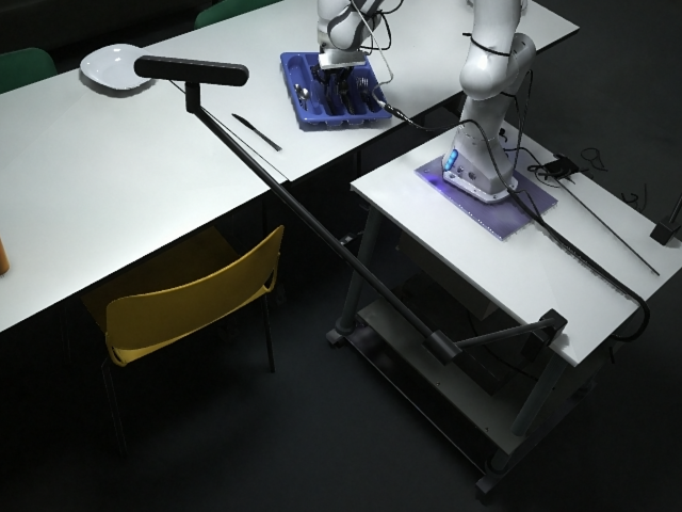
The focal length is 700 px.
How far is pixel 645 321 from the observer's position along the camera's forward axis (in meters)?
1.739

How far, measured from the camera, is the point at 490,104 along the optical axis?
5.846 ft

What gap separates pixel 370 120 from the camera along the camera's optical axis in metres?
2.128

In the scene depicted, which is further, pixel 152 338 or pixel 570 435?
pixel 570 435

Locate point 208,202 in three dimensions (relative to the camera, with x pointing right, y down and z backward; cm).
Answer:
(-34.4, -14.0, -182.8)

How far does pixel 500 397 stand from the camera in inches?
80.29

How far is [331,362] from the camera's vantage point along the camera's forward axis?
7.939 feet

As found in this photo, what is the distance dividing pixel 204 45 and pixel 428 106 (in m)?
0.761

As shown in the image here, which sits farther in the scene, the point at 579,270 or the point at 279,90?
the point at 279,90

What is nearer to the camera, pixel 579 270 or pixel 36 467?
pixel 579 270

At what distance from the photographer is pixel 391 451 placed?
222.3 cm

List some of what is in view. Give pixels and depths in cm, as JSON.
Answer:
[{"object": "white bowl", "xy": [109, 67], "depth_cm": 215.0}, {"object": "yellow chair", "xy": [162, 317], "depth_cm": 165.8}]

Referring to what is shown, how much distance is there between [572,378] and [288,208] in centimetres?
133.8

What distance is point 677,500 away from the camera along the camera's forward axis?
222.5 cm

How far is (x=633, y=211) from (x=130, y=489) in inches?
65.15

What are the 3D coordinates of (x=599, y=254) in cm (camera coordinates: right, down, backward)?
(68.7, -0.4, -183.5)

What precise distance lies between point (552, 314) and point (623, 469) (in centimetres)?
99.2

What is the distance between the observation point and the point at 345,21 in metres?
1.795
